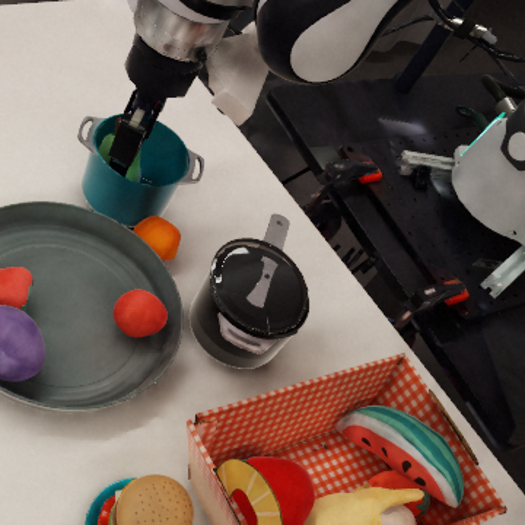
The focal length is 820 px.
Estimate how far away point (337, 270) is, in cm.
102.8
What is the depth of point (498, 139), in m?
1.054
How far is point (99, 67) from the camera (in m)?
1.109
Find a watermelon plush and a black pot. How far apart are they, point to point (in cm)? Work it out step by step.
Watermelon plush: pixel (435, 474), depth: about 76.2 cm
Black pot: pixel (222, 328), depth: about 80.6 cm
Gap across the image: about 23.8 cm
Depth gap = 80.6 - 76.2 = 4.4 cm
Distance = sqrt(gap across the image^2 + depth gap^2) = sqrt(23.8^2 + 4.4^2) = 24.2 cm
